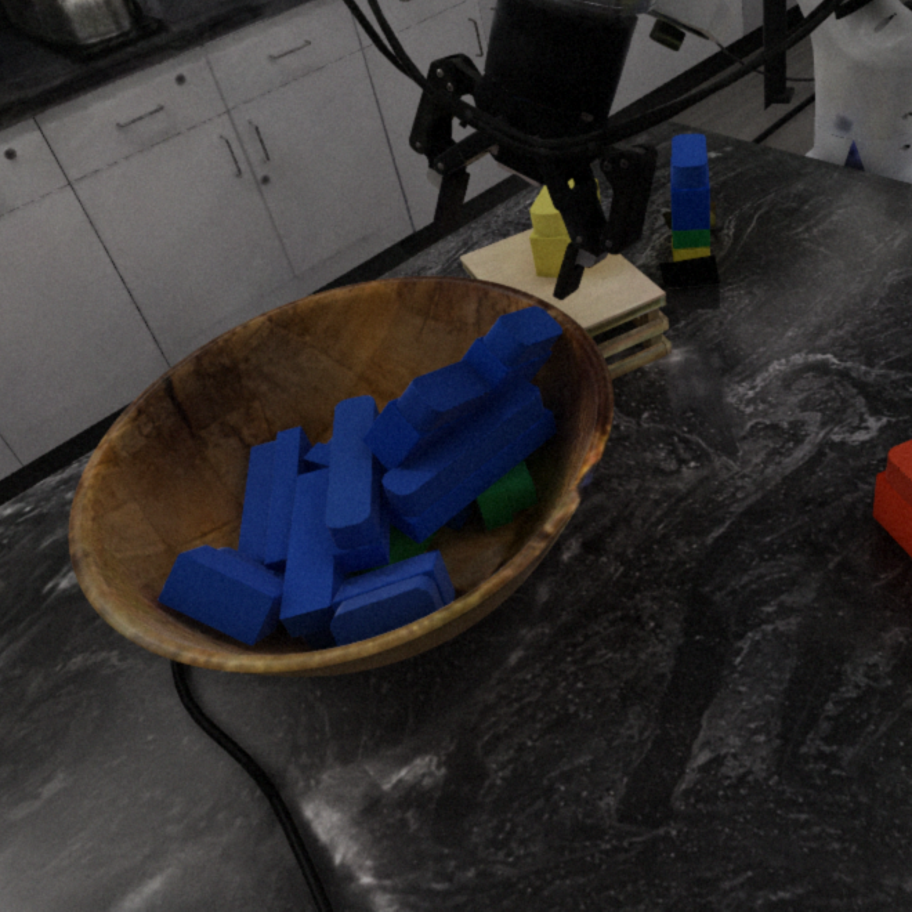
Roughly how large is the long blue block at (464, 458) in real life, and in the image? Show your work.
Physical size ≈ 12.7 cm
Endpoints: (389, 519), (541, 397)
Size in the image = sqrt((541 - 389)^2 + (519 - 397)^2) = 195 px
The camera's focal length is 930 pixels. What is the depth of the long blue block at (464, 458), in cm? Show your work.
Depth = focal length * physical size / size in the image = 930 * 12.7 / 195 = 60.6 cm
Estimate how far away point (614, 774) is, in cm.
49.0
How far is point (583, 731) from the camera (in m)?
0.511
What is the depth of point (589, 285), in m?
0.738
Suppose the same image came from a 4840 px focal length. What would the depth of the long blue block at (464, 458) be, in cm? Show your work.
Depth = focal length * physical size / size in the image = 4840 * 12.7 / 195 = 315.2 cm
